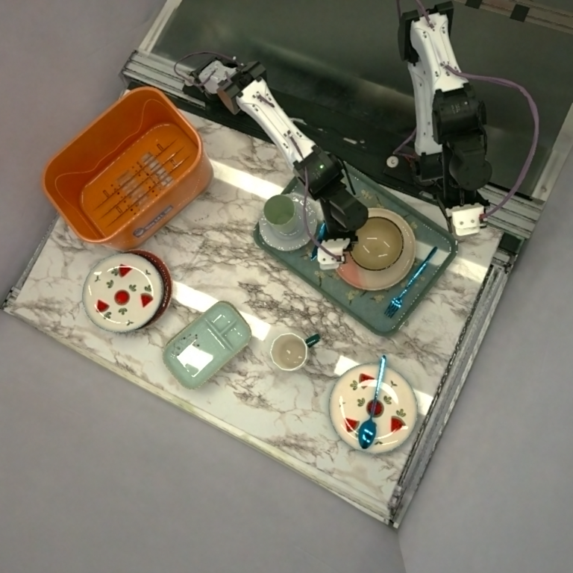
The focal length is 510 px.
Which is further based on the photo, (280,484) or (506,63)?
(506,63)

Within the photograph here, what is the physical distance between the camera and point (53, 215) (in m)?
1.47

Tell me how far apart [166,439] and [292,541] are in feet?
1.05

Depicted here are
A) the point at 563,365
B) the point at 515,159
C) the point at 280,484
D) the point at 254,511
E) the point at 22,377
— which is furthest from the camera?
the point at 515,159

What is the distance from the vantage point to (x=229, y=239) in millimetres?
1338

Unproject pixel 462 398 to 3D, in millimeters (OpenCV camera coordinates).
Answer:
(403, 258, 1169)

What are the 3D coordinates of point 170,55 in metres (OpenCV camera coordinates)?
(-0.334, -0.665, 1.468)

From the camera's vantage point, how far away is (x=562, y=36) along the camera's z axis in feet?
4.27

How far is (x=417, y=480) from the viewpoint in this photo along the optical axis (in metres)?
1.17

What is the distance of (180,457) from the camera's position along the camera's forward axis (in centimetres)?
92.9

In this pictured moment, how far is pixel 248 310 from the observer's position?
4.248 feet

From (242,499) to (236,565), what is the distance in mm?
236

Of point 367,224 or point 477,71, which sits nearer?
point 367,224

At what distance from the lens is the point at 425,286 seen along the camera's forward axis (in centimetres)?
123.3

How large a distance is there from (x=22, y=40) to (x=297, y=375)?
3.280 ft

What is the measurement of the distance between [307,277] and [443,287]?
1.093 ft

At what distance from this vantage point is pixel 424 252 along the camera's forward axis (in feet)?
4.10
